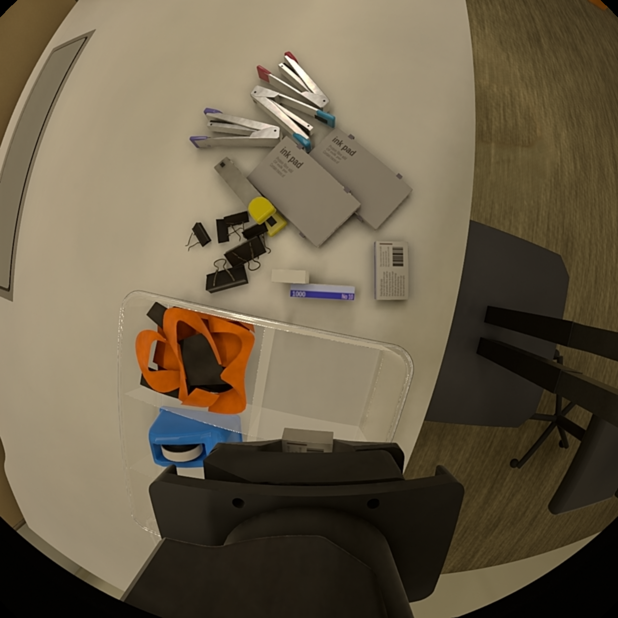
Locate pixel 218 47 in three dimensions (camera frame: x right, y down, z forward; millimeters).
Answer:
(-112, -324, 248)

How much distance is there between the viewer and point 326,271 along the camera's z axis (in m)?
0.270

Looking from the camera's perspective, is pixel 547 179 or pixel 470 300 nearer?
pixel 470 300

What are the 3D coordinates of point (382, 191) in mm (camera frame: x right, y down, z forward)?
(67, -108, 249)

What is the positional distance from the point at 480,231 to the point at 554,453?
1.314m

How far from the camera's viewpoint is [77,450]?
1.029 feet

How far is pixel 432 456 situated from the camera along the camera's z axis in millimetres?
1062

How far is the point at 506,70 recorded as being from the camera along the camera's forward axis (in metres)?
0.862

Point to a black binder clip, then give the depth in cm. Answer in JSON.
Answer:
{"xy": [216, 283], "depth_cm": 26.6}

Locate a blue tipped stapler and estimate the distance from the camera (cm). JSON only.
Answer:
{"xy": [261, 93], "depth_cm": 23.5}

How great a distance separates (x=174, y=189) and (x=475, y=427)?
131.2cm

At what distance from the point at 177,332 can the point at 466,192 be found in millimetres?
314

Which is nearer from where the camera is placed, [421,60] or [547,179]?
[421,60]

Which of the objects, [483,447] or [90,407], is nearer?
[90,407]

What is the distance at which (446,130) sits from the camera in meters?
0.247

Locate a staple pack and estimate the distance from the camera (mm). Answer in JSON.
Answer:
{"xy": [385, 276], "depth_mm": 256}

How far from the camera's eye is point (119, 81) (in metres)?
0.257

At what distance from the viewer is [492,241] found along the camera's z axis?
0.725 m

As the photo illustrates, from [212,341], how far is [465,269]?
74.1cm

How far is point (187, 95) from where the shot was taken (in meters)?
0.257
